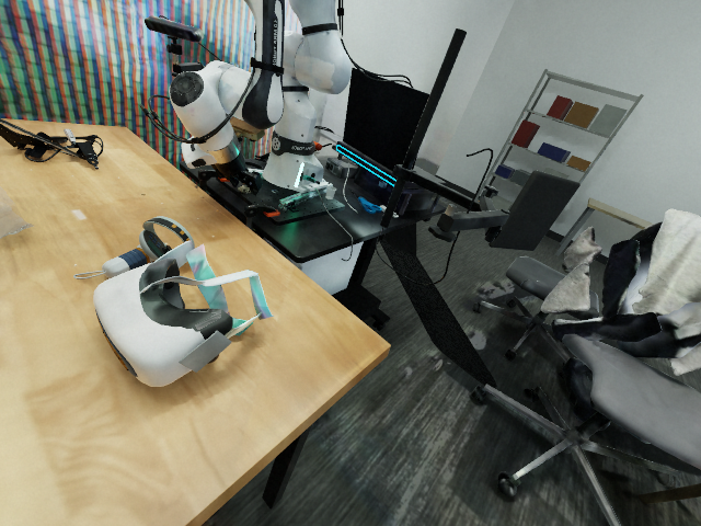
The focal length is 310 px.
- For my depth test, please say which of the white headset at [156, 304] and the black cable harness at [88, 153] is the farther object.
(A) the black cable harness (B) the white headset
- A
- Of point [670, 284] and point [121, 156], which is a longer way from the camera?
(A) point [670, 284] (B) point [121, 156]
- A
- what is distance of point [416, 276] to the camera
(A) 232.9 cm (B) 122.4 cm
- A
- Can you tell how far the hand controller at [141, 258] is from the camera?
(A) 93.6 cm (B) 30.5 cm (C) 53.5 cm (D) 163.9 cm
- C
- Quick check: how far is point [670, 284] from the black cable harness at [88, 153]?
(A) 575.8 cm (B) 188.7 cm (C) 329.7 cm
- B
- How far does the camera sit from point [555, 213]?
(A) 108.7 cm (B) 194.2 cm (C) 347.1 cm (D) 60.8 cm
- B
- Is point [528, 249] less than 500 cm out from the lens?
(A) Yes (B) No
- A
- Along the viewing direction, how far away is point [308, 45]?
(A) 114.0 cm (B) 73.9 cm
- B
